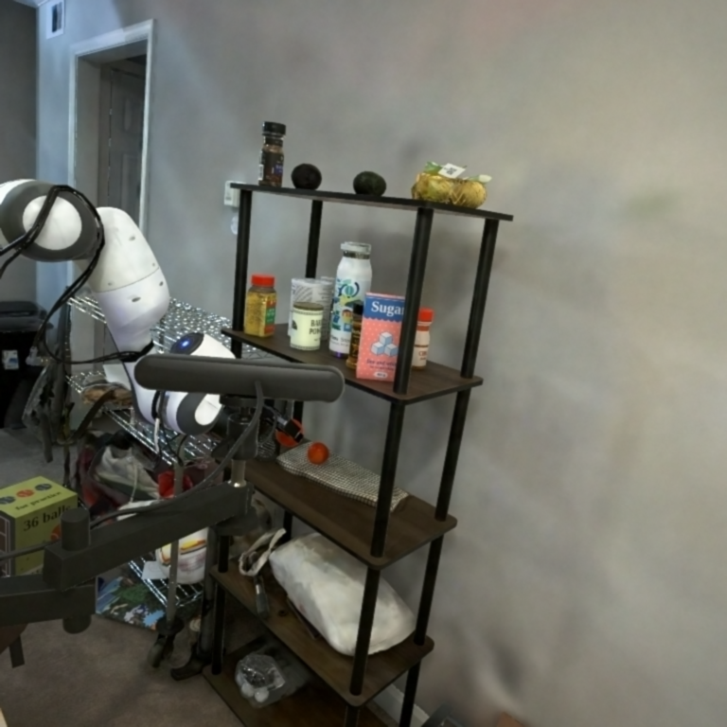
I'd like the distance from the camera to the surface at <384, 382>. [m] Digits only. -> 1.08
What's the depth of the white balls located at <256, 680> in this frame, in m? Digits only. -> 1.54
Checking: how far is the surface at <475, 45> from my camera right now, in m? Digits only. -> 1.27
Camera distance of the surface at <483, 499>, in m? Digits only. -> 1.35
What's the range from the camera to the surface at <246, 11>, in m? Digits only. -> 1.83
